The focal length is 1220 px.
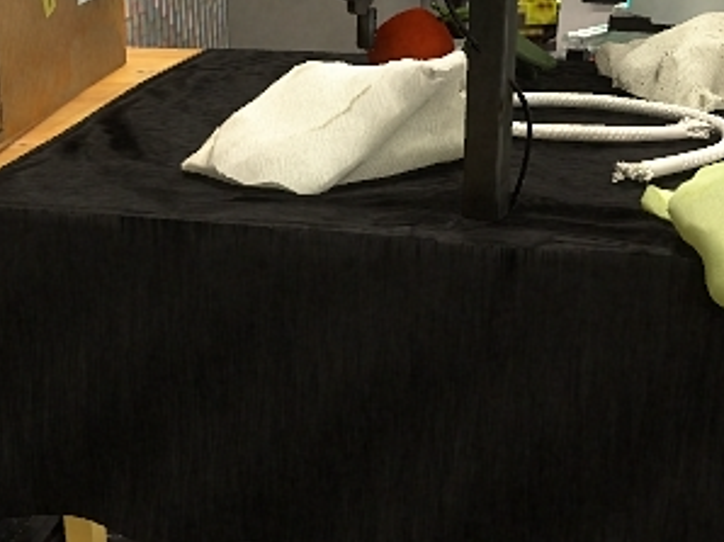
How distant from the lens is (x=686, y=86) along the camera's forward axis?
1.05 meters

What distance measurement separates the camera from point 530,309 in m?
0.72

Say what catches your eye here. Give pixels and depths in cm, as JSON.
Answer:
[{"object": "white rope", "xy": [698, 122], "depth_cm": 94.6}, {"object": "white towel", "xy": [669, 64], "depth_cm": 105.7}, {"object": "white cloth", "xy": [348, 134], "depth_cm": 81.5}]

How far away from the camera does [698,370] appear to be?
70.8cm

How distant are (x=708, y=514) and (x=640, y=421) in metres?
0.07

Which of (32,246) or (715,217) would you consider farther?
(32,246)

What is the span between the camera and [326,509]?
2.589 feet

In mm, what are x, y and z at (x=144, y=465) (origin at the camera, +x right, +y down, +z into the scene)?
(-146, 131, 809)

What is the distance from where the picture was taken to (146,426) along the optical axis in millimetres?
799

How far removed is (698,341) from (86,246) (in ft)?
1.23

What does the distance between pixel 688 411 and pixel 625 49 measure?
560mm

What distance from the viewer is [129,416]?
795 millimetres

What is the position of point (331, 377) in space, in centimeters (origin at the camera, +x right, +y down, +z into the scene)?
(-1.9, 6.6, 75.3)

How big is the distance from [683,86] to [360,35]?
0.28 meters

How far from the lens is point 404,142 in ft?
2.77

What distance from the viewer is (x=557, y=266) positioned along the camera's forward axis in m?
0.71

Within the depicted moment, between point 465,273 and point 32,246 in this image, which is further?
point 32,246

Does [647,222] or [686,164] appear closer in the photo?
[647,222]
